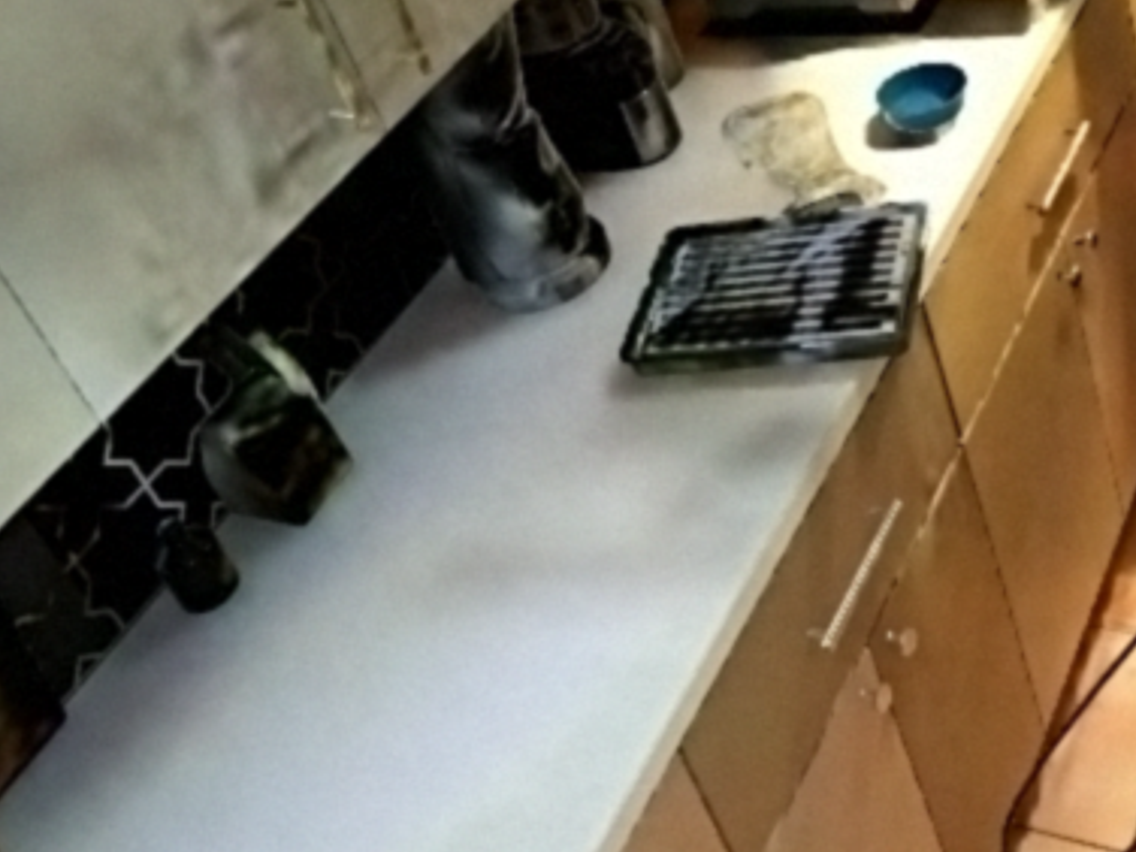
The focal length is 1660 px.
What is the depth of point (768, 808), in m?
1.590
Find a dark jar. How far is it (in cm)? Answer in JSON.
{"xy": [191, 575], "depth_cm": 168.0}
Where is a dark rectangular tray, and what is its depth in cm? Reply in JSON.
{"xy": [802, 355], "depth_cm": 174.7}
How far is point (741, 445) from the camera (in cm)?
168.2
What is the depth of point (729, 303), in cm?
184.0
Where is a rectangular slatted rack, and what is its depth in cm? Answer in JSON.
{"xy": [787, 297], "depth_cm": 181.9}
